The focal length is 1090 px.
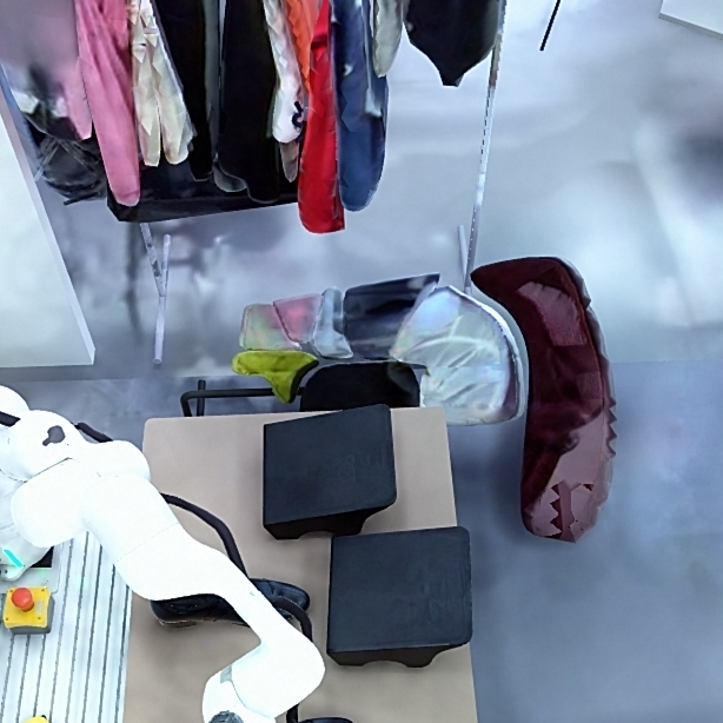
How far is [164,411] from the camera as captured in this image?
3.23 meters

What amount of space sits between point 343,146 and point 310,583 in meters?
1.01

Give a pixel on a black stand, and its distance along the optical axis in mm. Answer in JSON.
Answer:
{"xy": [428, 594], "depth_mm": 1838}

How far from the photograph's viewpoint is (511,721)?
2704mm

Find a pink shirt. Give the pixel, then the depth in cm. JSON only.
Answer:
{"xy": [106, 77], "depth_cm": 235.7}

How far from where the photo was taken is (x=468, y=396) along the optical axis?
2488 millimetres

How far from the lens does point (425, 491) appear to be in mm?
2072

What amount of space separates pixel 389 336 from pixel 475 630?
0.80 metres

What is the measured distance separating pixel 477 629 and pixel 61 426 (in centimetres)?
157.8

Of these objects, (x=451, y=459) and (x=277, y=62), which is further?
(x=451, y=459)

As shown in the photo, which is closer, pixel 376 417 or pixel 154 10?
pixel 376 417

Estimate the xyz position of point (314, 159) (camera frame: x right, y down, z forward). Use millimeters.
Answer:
(-103, -447, 2417)

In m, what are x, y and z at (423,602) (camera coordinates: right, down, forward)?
(0.105, 0.407, 1.831)

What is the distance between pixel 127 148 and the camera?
8.313 feet

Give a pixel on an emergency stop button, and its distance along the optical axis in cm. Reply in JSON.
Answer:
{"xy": [35, 603], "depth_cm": 202.2}

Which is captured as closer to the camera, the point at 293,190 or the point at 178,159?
the point at 178,159

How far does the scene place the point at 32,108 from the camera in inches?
96.05

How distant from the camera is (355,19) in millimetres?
2167

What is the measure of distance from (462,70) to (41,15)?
902 mm

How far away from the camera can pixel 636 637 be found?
2825 mm
